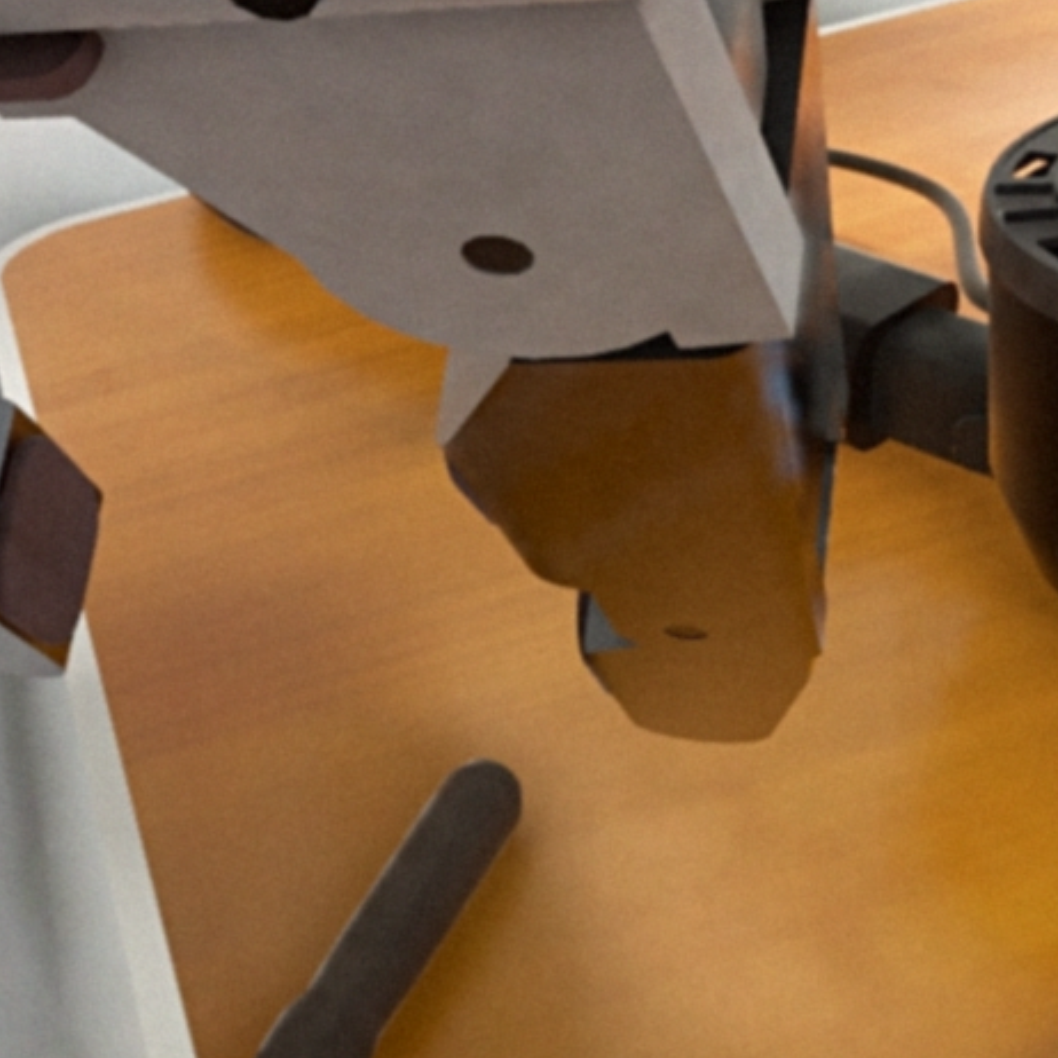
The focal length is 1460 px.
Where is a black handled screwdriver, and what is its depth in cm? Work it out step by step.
Position in the image: (337, 1001)
Opposite edges: (311, 980), (384, 1029)
Apparent size = √((384 - 311)² + (1029 - 980)²) = 88 px
Physical size ≈ 1.6 cm
Distance = focal length × physical size / apparent size = 1460 × 1.6 / 88 = 26.5 cm
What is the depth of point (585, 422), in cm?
11.9
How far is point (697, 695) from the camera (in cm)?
20.1
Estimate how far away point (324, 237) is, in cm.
9.8
